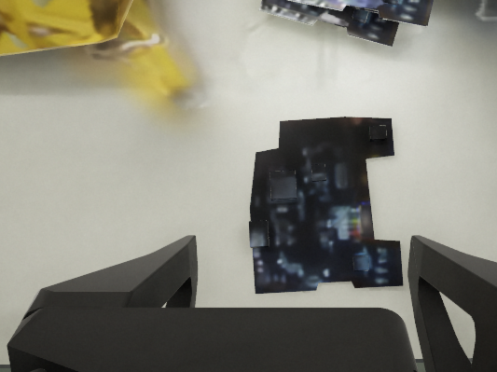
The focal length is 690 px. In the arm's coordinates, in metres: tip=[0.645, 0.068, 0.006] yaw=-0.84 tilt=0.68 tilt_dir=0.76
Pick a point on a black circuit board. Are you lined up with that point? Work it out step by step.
Black circuit board: at (330, 188)
Going straight down, the gripper lands at: (302, 264)
Error right in the picture ≈ 0.009 m
Error up in the picture ≈ 0.027 m
Picture right, in the arm's axes = (cos(yaw), sin(yaw)) = (cos(-0.84), sin(-0.84)) = (0.667, -0.745)
Picture up, in the arm's axes = (-sin(yaw), cos(yaw)) = (0.745, 0.667)
Move = error right · picture right + error up · picture up = 0.009 · (0.667, -0.745) + 0.027 · (0.745, 0.667) = (0.026, 0.011) m
New position = tip + move = (0.645, 0.068) + (0.026, 0.011) = (0.671, 0.079) m
Distance to move = √(0.026² + 0.011²) = 0.028 m
Lined up (within 0.02 m)? 0.028 ≥ 0.02, so no
